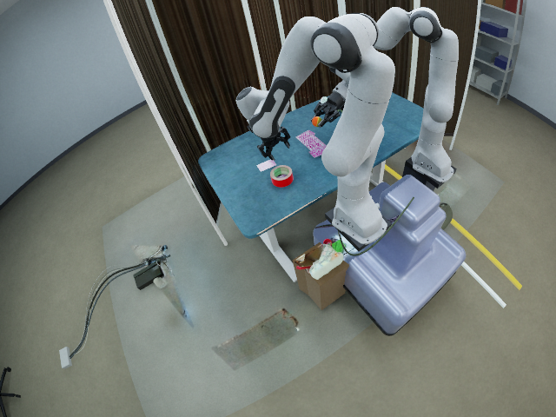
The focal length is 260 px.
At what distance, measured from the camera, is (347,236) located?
0.94m

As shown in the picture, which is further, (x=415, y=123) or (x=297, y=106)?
(x=297, y=106)

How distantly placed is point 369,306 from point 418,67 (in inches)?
69.96

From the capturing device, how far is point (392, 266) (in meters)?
1.19

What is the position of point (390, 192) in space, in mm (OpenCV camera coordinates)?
(466, -67, 1025)

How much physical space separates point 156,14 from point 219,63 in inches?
19.80

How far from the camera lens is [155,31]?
1.15 meters

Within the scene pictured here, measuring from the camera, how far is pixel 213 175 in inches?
52.35

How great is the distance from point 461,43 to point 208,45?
184.6 cm

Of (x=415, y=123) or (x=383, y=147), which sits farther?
(x=415, y=123)

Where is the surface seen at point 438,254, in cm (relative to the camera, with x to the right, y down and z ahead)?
(84.1, 23.9, 119.6)

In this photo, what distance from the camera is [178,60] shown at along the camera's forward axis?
4.414ft

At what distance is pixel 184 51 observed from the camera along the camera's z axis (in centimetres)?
130.9

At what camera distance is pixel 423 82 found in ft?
5.72

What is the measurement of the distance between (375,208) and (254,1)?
1.38m

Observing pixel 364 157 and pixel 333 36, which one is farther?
pixel 364 157

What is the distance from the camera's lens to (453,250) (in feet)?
3.87
